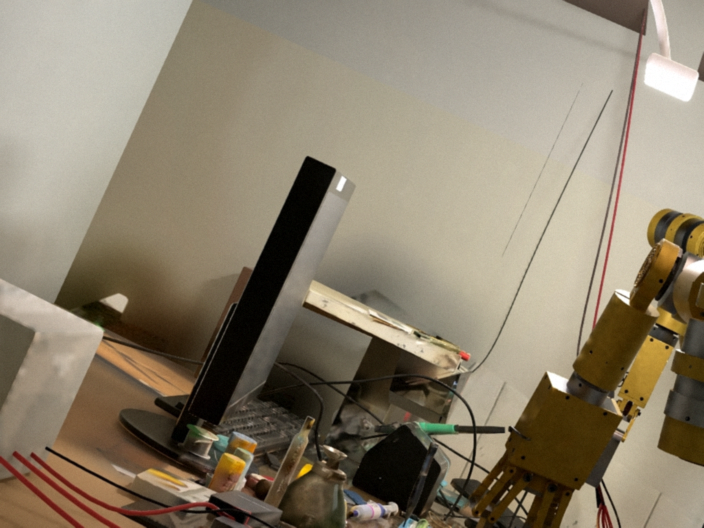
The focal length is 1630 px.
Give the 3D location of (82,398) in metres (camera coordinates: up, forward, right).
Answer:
(-0.169, 2.042, -0.339)

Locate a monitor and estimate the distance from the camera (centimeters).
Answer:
[320, 208], 180.6 centimeters

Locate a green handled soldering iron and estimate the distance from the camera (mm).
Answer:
(449, 430), 2357 mm

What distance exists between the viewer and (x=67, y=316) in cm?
152.8

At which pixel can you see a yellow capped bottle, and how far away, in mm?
(219, 481), 1754 mm

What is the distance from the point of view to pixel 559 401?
1.639m

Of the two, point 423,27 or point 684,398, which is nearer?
point 684,398

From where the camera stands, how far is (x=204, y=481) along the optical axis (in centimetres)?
186.0

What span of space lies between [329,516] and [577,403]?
322 mm

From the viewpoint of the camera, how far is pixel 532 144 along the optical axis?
262.7cm

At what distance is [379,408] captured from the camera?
8.206 feet

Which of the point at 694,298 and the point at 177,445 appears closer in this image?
the point at 694,298

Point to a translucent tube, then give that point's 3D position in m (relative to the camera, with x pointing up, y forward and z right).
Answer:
(287, 465), at (-0.221, 1.784, -0.070)

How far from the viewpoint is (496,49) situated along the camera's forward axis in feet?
8.669

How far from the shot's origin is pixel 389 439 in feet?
7.457

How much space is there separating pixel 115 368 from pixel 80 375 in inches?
33.39

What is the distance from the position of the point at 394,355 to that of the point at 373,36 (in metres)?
0.545

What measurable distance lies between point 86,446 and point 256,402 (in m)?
0.754

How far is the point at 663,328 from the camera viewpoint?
2.256 m

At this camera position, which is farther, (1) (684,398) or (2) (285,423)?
(2) (285,423)

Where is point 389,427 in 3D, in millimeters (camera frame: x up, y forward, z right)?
(-238, 2368, 55)

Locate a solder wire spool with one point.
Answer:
[199, 441]
